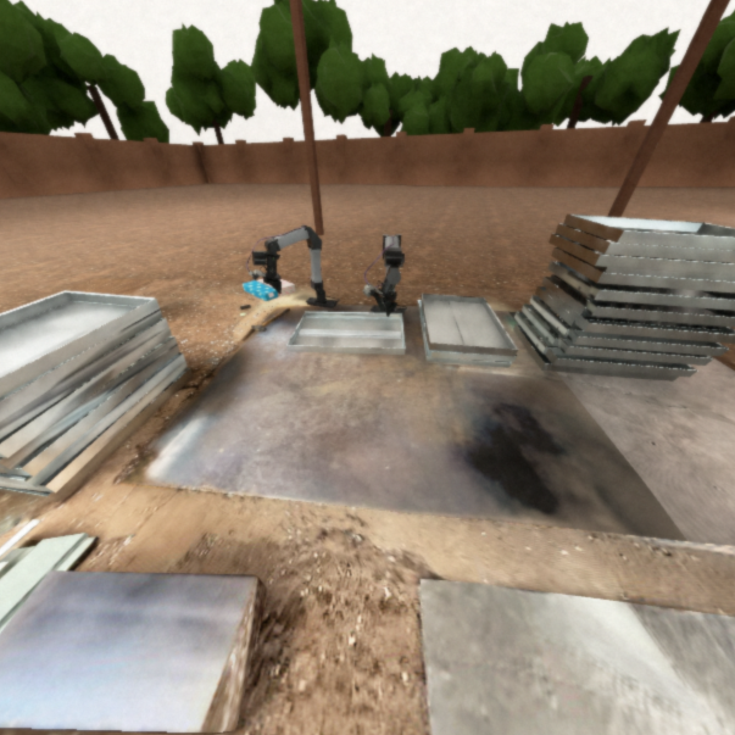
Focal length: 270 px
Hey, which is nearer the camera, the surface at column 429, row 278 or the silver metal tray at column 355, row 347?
The silver metal tray at column 355, row 347.
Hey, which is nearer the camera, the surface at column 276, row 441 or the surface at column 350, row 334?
The surface at column 276, row 441.
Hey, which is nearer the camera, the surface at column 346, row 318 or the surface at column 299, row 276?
The surface at column 346, row 318.
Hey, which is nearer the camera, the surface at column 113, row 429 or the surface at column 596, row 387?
The surface at column 113, row 429.
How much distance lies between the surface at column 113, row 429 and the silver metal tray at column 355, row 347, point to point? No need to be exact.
About 95 centimetres.
